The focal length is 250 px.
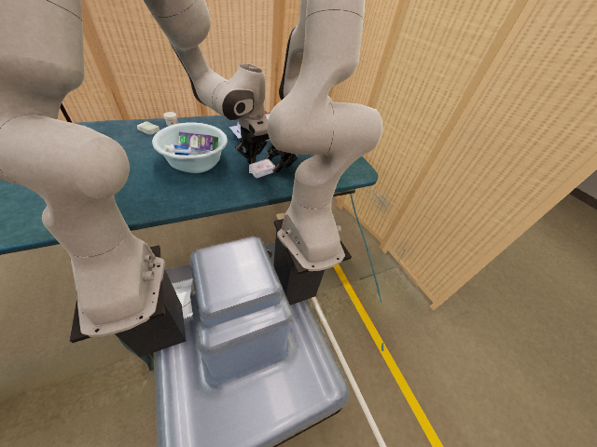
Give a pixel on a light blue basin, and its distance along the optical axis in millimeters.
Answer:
[206,161], 901 millimeters

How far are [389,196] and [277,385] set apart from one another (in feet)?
4.11

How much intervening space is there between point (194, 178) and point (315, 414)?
88.6 centimetres

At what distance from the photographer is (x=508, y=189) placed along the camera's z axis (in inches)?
40.42

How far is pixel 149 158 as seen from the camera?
0.96 m

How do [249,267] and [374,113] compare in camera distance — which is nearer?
[374,113]

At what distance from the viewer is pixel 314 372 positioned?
84.6 centimetres

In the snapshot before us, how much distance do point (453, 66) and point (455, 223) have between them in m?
0.72

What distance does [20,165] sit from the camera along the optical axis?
0.33 m

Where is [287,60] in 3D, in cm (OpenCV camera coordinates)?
(-3.4, -52.1, 80.0)

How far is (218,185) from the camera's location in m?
0.90

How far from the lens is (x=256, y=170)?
94.2 centimetres

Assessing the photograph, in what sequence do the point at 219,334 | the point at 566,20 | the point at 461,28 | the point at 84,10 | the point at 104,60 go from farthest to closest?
the point at 104,60 > the point at 84,10 > the point at 461,28 > the point at 566,20 > the point at 219,334

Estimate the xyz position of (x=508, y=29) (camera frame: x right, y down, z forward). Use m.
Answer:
(0.762, -0.705, 0.905)

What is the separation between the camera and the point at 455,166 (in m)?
1.20

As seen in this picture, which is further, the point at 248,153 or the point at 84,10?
the point at 84,10

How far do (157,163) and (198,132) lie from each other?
0.668 feet

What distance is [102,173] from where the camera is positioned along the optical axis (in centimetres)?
35.2
